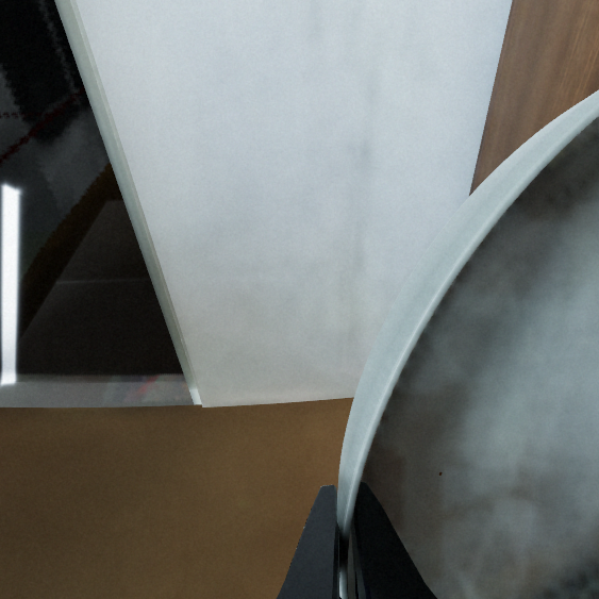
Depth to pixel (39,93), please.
448 mm.
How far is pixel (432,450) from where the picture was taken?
Depth: 103 mm.
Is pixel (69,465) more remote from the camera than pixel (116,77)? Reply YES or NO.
YES.
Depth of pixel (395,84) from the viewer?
It's roughly 402 mm from the lens.
